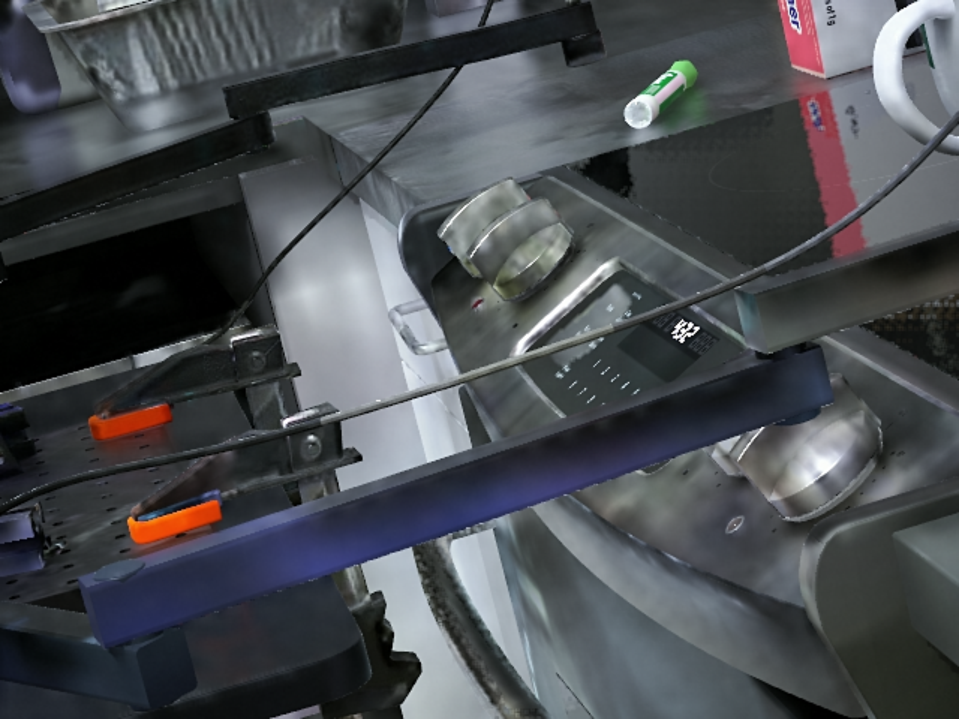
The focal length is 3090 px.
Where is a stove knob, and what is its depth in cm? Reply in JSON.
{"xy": [525, 234], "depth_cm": 165.3}
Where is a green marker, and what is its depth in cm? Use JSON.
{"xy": [652, 108], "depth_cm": 192.9}
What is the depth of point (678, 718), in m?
1.444
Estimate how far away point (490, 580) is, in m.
2.195
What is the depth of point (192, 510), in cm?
136.0
